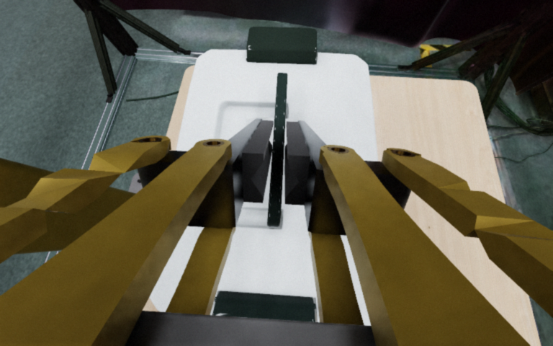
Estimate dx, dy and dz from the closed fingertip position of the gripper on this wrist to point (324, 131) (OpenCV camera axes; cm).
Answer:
(3.9, -1.1, 3.6)

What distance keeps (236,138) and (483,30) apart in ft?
5.838

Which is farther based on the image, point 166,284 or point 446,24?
point 446,24

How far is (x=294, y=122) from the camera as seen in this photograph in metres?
0.123

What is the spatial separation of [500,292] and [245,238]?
1.294ft

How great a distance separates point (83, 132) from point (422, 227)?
1560 mm

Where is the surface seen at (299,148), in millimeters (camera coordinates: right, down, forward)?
(9, -9, 73)

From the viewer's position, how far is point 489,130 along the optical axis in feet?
3.403

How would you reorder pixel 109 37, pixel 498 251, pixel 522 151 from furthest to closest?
pixel 109 37 → pixel 522 151 → pixel 498 251

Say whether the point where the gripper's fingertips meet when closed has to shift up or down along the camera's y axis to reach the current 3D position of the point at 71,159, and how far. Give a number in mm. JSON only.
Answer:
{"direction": "up", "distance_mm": 48}

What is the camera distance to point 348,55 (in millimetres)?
187

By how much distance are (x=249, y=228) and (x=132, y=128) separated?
4.149 feet

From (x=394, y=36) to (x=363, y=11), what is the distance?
0.809 feet

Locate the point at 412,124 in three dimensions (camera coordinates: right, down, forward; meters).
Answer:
(0.255, -0.091, 0.363)

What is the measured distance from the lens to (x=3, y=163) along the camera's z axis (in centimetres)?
32.1

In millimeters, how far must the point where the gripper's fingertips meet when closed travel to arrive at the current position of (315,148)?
62

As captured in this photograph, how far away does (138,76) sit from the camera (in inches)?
46.75

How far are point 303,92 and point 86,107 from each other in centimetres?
152.1

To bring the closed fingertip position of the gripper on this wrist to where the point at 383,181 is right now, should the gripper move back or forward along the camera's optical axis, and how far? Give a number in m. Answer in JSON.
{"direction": "back", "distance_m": 0.076}

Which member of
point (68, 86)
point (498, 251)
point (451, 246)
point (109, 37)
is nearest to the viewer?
point (498, 251)

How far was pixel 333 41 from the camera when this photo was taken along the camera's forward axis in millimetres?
1232

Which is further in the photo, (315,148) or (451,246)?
(451,246)

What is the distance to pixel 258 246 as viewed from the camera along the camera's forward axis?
0.141m

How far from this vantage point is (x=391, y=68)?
1140 millimetres

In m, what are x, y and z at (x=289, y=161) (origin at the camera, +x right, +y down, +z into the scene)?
(0.005, -0.004, 0.067)

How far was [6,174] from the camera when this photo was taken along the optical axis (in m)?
0.323
